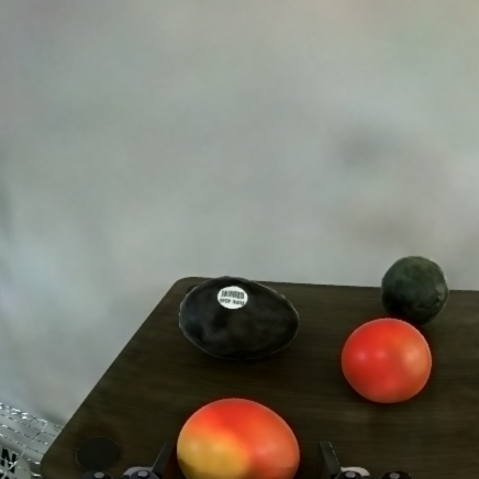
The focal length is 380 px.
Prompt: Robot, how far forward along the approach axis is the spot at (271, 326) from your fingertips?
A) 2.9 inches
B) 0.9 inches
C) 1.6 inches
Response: A) 2.9 inches

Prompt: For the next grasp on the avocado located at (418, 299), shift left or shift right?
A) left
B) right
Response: B) right

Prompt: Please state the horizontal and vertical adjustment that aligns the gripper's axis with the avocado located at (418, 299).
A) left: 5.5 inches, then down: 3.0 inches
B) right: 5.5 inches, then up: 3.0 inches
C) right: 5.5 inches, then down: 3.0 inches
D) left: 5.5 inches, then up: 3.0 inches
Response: B) right: 5.5 inches, then up: 3.0 inches

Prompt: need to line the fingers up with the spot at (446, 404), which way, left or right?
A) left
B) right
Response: B) right

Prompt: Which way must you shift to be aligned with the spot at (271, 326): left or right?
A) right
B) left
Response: A) right

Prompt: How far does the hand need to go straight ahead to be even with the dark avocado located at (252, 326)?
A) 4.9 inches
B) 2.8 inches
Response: B) 2.8 inches

